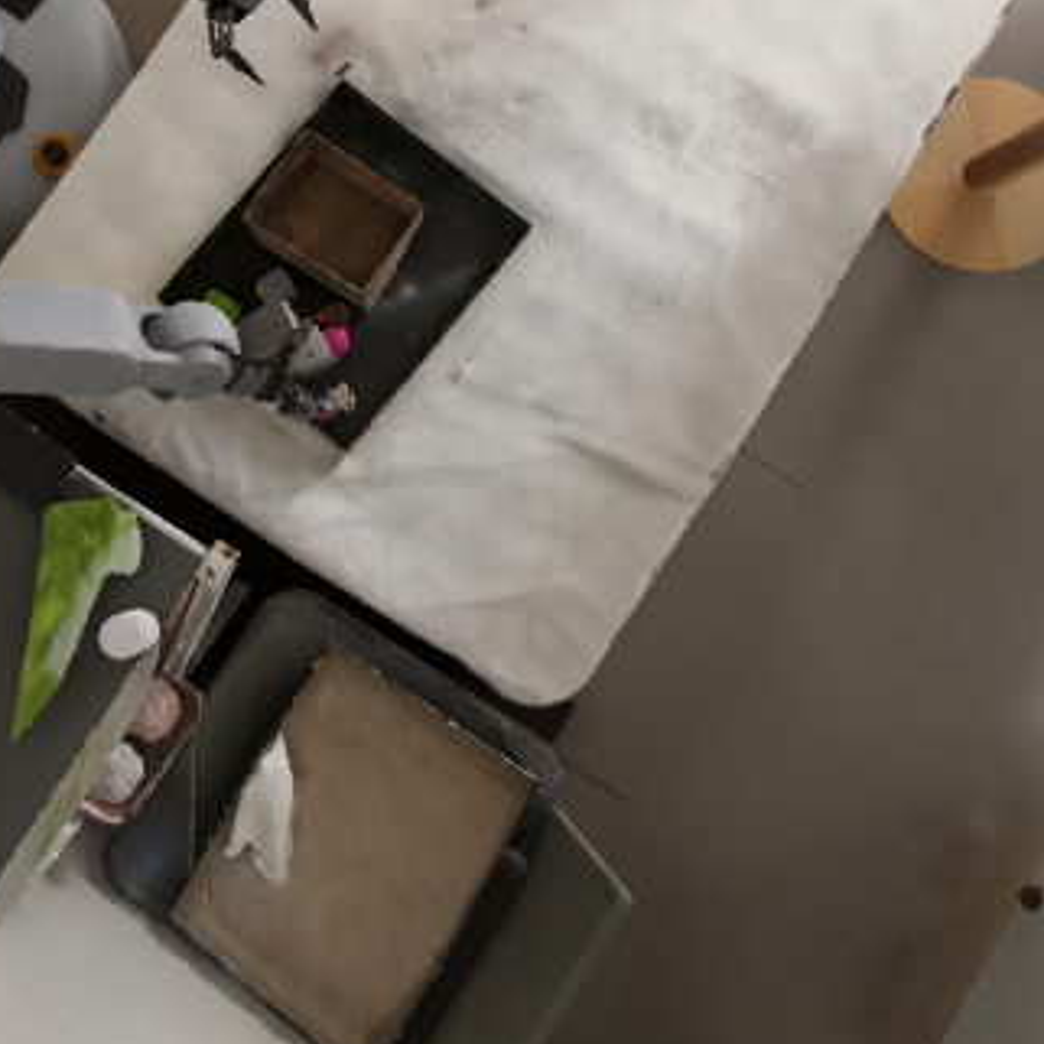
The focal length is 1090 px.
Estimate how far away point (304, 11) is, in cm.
135.5
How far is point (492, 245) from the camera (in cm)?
150.2
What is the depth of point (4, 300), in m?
1.031
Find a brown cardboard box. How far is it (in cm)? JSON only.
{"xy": [317, 180], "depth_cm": 150.8}
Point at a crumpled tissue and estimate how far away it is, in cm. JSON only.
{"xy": [265, 804], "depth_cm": 140.2}
